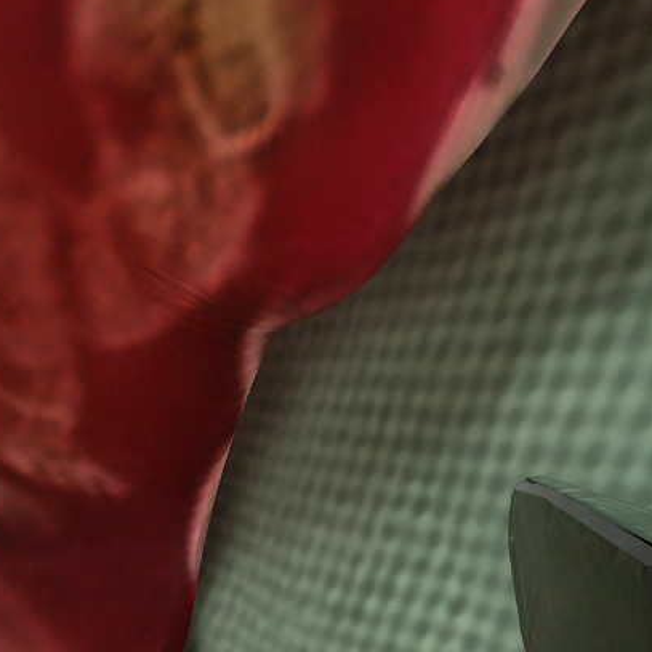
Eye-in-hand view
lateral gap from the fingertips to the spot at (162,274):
Left 1.9 cm
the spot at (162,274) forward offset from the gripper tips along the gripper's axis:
5.3 cm
